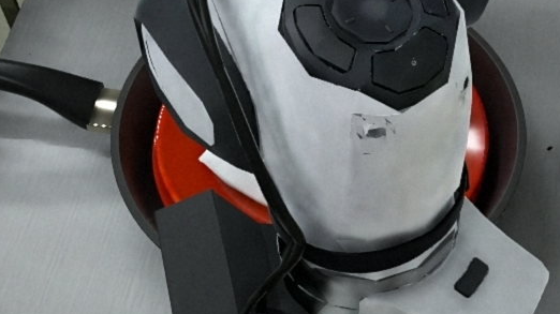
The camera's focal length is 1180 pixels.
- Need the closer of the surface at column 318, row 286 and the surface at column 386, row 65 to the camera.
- the surface at column 386, row 65
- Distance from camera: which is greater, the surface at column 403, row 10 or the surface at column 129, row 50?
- the surface at column 129, row 50
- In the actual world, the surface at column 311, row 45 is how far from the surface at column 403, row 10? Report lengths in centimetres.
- approx. 3.9 centimeters
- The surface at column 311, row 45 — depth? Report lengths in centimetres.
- approx. 44.4 centimeters
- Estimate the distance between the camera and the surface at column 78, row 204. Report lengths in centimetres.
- approx. 92.7 centimeters
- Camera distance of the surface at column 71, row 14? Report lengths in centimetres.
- approx. 105.2 centimeters
